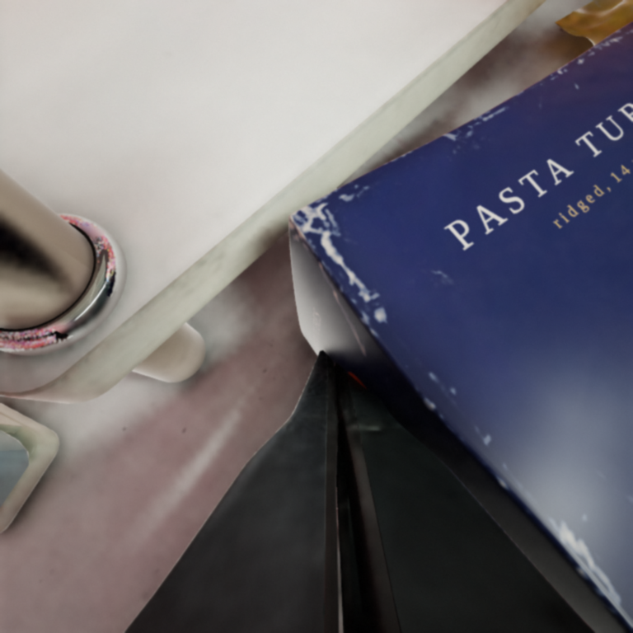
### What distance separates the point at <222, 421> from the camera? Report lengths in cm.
11.9

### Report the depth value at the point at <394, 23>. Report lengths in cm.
9.6

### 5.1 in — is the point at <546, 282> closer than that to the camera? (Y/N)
Y.

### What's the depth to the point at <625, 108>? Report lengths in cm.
8.1

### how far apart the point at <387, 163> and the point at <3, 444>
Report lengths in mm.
135

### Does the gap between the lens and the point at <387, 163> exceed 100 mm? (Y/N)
N.

